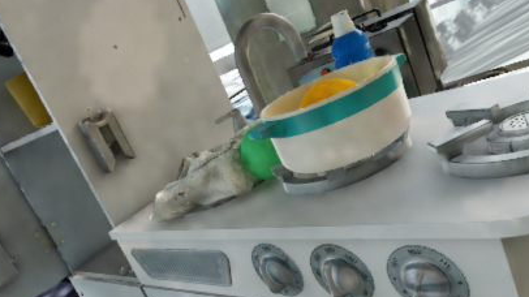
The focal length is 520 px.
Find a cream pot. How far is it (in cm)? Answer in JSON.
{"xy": [336, 130], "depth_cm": 41.4}
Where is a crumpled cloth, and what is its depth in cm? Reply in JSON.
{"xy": [220, 171], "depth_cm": 57.8}
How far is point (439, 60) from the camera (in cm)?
215.5
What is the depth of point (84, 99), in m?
0.688
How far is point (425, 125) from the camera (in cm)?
52.1
